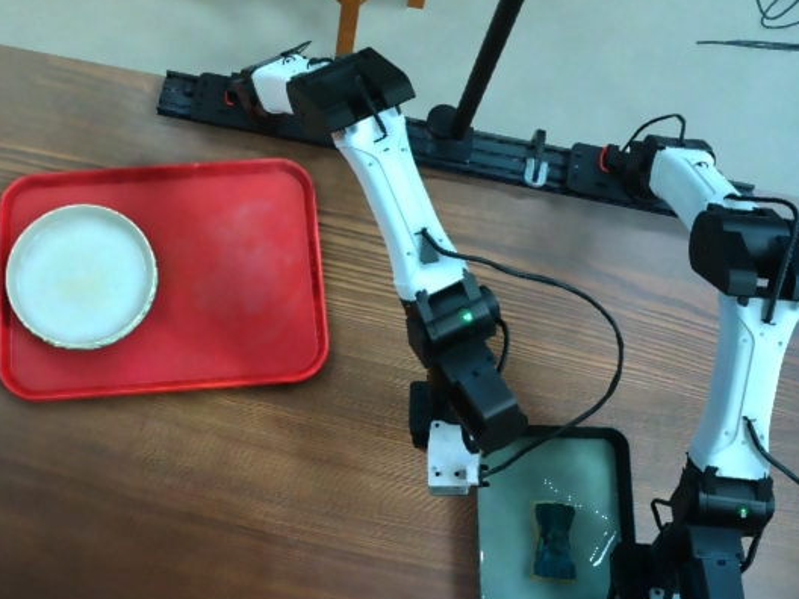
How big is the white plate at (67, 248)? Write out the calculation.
Actual size ≈ 18.5 cm
Edges: (13, 309), (148, 242)
Apparent size = sqrt((148 - 13)^2 + (309 - 242)^2) = 151 px
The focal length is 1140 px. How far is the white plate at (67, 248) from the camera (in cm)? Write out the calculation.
Depth = focal length * actual size / apparent size = 1140 * 18.5 / 151 = 139.7 cm
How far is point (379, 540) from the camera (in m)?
1.355
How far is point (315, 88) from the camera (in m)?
1.102
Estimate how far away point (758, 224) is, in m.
1.111
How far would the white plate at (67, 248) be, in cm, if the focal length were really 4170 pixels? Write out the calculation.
Depth = focal length * actual size / apparent size = 4170 * 18.5 / 151 = 510.9 cm
